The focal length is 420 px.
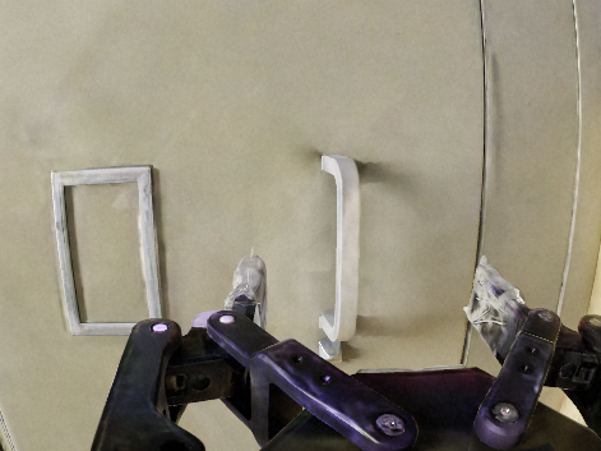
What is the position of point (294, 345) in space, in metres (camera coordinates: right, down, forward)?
(-0.001, 0.029, 0.098)

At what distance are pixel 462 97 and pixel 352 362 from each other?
0.543ft

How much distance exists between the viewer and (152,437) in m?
0.07

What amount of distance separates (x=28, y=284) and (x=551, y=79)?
1.110 feet

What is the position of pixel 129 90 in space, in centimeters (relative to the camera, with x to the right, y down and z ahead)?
(-8.3, -6.6, 18.5)

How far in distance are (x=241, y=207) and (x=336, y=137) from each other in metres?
0.06

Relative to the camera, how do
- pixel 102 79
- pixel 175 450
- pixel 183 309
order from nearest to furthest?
pixel 175 450, pixel 102 79, pixel 183 309

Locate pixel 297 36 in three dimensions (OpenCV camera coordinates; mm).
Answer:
(-1, -94, 196)

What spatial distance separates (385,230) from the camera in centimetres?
22.6

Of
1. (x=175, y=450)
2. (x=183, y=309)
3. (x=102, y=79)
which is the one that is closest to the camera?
(x=175, y=450)

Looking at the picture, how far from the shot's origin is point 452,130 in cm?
22.2

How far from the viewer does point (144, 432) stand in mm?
72

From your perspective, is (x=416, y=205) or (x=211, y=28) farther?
(x=416, y=205)

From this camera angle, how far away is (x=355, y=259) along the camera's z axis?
7.54 inches

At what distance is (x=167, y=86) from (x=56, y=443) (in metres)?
0.23

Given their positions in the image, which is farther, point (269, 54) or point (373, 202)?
point (373, 202)

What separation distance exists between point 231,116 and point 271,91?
2.3cm

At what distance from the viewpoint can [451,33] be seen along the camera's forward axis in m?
0.21

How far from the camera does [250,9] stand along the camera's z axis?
189 mm

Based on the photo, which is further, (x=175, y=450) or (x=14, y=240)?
(x=14, y=240)

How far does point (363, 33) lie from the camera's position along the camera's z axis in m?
0.20

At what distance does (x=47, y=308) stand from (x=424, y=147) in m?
0.22

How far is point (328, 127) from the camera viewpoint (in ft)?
0.68
